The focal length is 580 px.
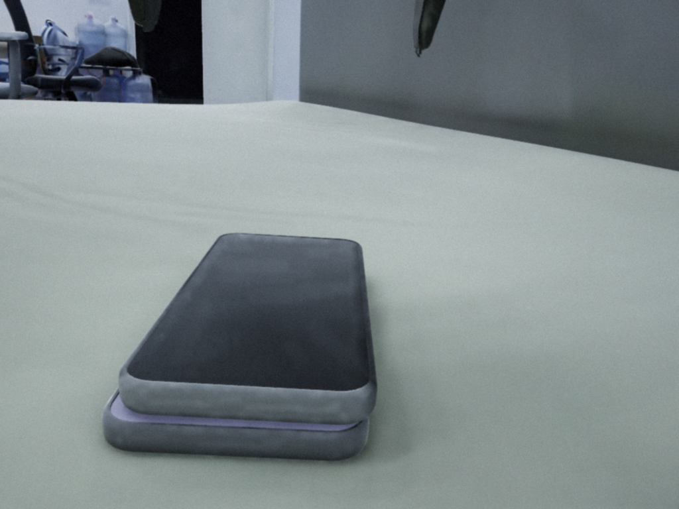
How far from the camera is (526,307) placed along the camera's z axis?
0.282 meters

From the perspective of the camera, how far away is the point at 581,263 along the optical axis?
0.359 meters

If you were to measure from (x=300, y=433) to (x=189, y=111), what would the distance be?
120.7 cm

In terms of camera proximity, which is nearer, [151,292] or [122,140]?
[151,292]

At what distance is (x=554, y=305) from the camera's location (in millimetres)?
288

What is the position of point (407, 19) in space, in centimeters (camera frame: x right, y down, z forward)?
(12.9, -44.7, 109.9)

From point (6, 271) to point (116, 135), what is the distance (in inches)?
22.74

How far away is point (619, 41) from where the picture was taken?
2.366 feet

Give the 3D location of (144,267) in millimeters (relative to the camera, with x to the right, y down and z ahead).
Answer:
(-102, 7, 301)

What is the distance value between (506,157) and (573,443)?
63.0 centimetres

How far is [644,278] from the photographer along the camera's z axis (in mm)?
340

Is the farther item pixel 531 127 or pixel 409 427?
pixel 531 127

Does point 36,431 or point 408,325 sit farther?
point 408,325

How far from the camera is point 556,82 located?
812 mm

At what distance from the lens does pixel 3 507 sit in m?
0.139

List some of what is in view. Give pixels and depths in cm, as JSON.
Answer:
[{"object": "black phone", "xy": [264, 315], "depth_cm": 20.8}]

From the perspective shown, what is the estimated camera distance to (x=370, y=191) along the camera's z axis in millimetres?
536

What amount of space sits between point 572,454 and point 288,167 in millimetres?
508
